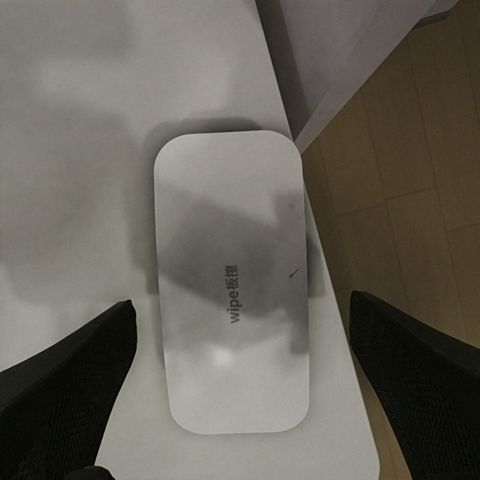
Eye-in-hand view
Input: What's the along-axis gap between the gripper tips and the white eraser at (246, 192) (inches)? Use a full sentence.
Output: The forward distance from the fingertips along the gripper's axis to the white eraser at (246, 192) is 0.3in.
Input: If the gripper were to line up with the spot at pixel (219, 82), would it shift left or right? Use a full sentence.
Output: Aligning the TCP with the spot at pixel (219, 82) requires a shift to the left.
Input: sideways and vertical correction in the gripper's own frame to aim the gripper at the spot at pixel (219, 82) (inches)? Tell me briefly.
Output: Go 0.4in to the left and 3.8in up.
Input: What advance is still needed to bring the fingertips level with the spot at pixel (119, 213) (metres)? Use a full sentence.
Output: The approach-axis offset between the TCP and the spot at pixel (119, 213) is 0.034m.
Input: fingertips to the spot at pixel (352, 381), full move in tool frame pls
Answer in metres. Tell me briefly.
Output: It's 0.056m to the right, 0.046m down and 0.009m forward.
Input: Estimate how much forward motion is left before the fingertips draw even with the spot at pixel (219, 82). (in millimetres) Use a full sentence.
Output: Only counting the approach direction, the spot at pixel (219, 82) is forward of the fingertip plane by 49mm.
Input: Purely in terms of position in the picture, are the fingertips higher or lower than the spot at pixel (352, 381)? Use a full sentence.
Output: In the picture, the fingertips appear higher than the spot at pixel (352, 381).
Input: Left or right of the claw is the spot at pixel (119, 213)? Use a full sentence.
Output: Measured against the claw, the spot at pixel (119, 213) lies left.
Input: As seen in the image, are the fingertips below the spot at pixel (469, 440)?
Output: No.
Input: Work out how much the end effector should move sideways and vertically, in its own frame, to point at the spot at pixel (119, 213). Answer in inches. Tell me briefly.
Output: Shift 2.4in to the left and 1.4in up.
